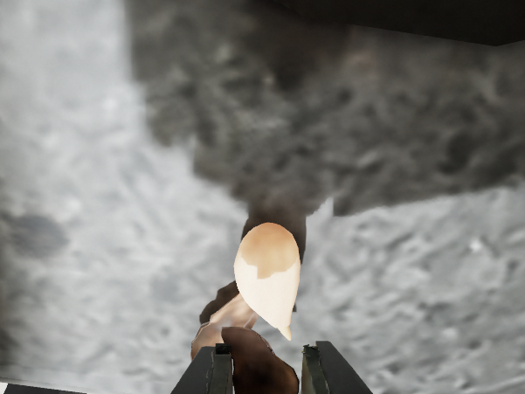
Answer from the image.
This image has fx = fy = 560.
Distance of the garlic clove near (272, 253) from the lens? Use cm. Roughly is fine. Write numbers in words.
eleven centimetres

